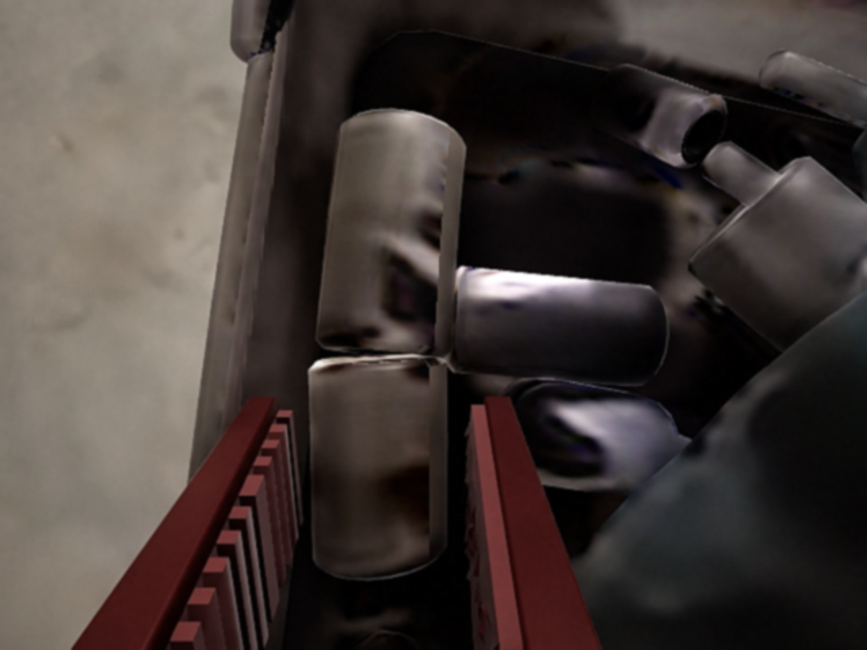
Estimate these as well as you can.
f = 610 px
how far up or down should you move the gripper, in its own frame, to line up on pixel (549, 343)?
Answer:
Move the gripper 1.7 centimeters up.
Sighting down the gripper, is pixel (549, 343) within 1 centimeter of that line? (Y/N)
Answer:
N
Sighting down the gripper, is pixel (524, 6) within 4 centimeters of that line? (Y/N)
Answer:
N
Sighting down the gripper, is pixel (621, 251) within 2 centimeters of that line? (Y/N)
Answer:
N
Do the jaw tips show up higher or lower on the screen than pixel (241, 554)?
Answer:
In the 2D image, the jaw tips appear higher than pixel (241, 554).
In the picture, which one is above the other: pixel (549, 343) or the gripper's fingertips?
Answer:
Pixel (549, 343) appears above the gripper's fingertips in the picture.
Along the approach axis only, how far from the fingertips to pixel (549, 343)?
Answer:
Pixel (549, 343): 0.7 centimeters.
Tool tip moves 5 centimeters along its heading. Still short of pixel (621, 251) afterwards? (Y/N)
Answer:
N
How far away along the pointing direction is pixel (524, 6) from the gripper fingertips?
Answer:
I'd say 5.5 centimeters.
